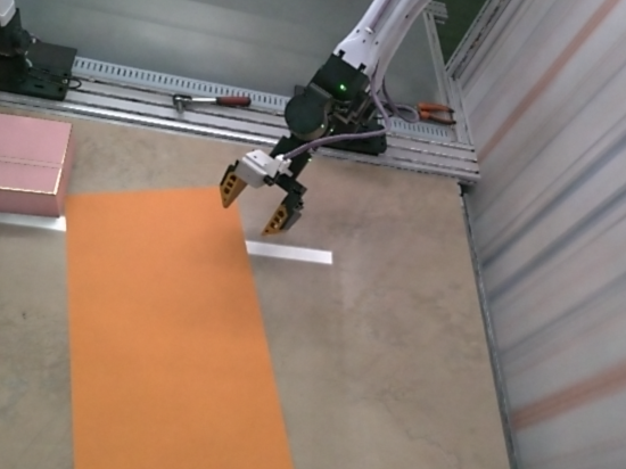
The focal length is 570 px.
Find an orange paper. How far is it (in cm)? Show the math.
Pixel: (174, 394)
Edge pixels: (71, 398), (276, 387)
Span in the image = sqrt((276 - 71)**2 + (398 - 387)**2) = 205 px
Physical span ~ 28.2 cm
Depth = focal length * physical span / span in the image = 570 * 28.2 / 205 = 78.4 cm
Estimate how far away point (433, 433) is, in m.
0.87
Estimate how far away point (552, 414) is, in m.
0.89
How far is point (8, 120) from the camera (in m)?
0.89
